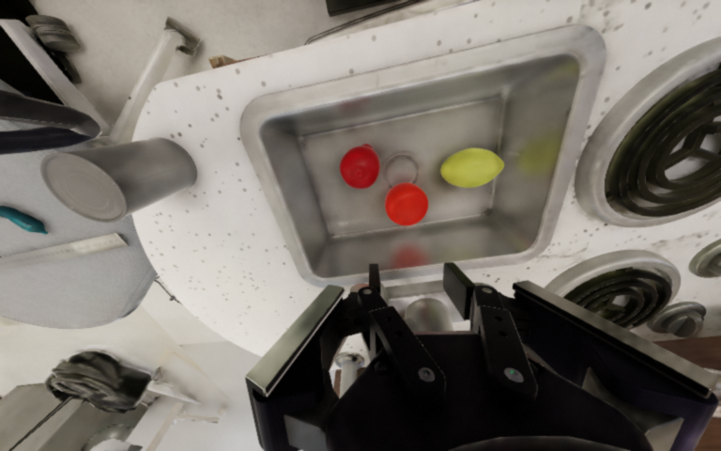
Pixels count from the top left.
Query: Would you say the yellow green lemon is left or right of the gripper?
Result: Right.
Query: what's the in-plane offset to the hob knob at (686, 321) from the tool tip's line
In meters, please.
Result: Right: 0.337 meters and down: 0.094 meters.
Query: Sideways and up-down adjustment to point the claw at the red toy bell pepper? In meters, please.
Result: Left: 0.044 meters and up: 0.077 meters.
Query: How far must the end effector move forward until its tips are level with the hob knob at (686, 321)? In meters, please.
Result: Around 0.068 meters.
Query: How much must you move, and which ways, to put your fingers on point (599, 311)? In meters, please.
Result: Right: 0.239 meters, down: 0.084 meters and forward: 0.071 meters.
Query: Estimate the straight-line distance from the gripper tips to the red tomato. In meters, please.
Result: Around 0.081 meters.
